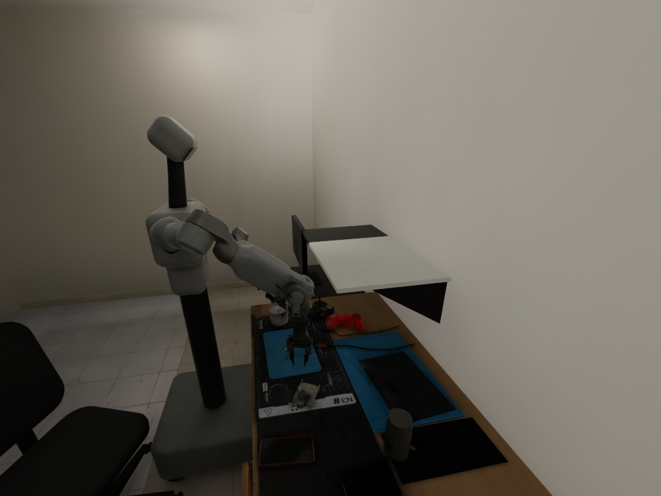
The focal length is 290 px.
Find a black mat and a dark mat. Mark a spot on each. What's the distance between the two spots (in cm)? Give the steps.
Black mat: pixel (438, 439), depth ≈ 84.7 cm
Dark mat: pixel (406, 394), depth ≈ 99.5 cm
Offset across the image ≈ 7.8 cm
Depth offset = 99.5 - 84.7 = 14.8 cm
Distance = sqrt(offset across the image^2 + depth offset^2) = sqrt(7.8^2 + 14.8^2) = 16.7 cm
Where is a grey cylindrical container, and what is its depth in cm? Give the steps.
Pixel: (401, 449)
Edges: (395, 461), (401, 408)
Span in the image = sqrt((401 - 395)^2 + (461 - 408)^2) = 53 px
Actual span ≈ 13.9 cm
Distance = focal length * actual span / span in the image = 290 * 13.9 / 53 = 76.1 cm
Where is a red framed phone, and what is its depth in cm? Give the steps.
Pixel: (285, 450)
Edges: (259, 453), (313, 448)
Span in the image = sqrt((313 - 259)^2 + (453 - 448)^2) = 54 px
Actual span ≈ 15.1 cm
Distance = focal length * actual span / span in the image = 290 * 15.1 / 54 = 81.1 cm
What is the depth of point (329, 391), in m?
1.022
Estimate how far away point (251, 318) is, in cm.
147.1
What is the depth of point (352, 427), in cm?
88.9
